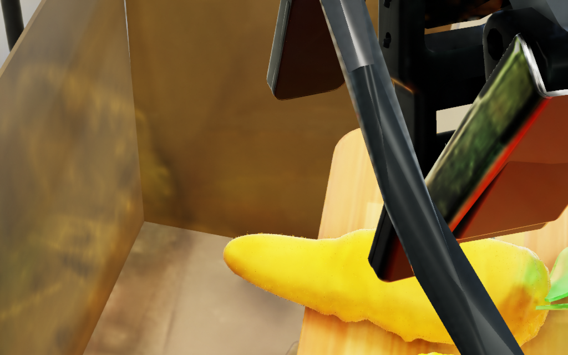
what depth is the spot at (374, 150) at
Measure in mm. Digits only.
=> 174
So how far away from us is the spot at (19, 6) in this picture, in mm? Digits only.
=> 1087
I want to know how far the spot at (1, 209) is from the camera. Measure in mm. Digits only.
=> 967
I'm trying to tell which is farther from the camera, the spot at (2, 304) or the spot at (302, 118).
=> spot at (302, 118)
